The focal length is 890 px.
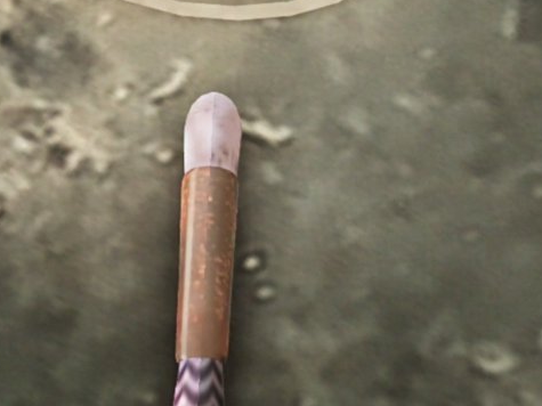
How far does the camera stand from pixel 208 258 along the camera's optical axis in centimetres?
13.6

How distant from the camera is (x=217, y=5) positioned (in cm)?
16.8

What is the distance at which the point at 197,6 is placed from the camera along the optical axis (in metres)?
0.167

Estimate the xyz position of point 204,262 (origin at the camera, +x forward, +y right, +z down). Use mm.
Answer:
(135, -10, 9)

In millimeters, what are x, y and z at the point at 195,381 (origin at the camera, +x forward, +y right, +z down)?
(128, -11, 26)

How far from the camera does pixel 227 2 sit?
16.8cm

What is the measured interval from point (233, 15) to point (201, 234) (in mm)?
49

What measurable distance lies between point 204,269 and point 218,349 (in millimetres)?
12

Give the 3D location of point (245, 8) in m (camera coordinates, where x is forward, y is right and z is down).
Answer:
(0.167, -0.005, -0.036)

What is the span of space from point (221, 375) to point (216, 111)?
4.3cm

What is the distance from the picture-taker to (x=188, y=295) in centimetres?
13.4

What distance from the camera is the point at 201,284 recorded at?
13.4 cm

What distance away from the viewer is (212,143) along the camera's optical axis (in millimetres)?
144

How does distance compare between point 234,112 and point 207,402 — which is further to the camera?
point 234,112

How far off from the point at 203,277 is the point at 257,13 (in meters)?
0.057

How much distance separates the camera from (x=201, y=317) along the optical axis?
132 mm

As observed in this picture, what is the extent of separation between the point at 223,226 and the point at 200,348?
0.020 m

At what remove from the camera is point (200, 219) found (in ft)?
0.454

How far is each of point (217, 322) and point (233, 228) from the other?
1.6 cm
